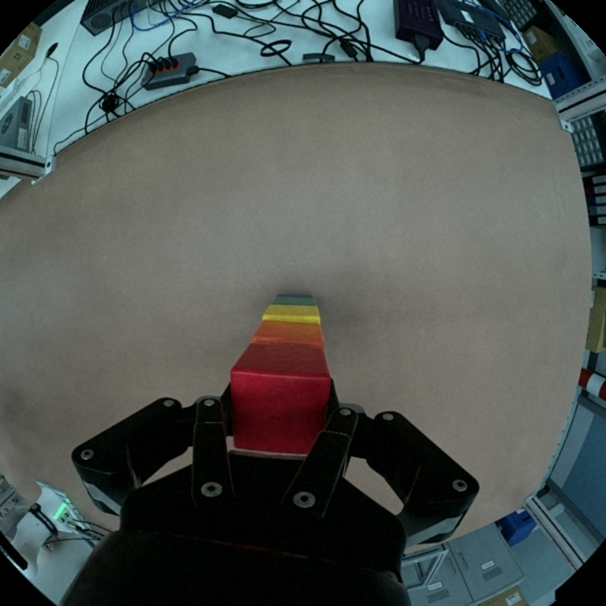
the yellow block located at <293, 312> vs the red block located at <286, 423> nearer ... the red block
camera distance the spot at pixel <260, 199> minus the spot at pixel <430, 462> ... 28.6 centimeters
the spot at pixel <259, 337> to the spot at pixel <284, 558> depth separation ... 15.3 centimeters
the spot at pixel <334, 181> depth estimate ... 35.5 centimeters
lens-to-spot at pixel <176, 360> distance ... 40.2 centimeters
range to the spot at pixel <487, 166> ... 34.4 centimeters
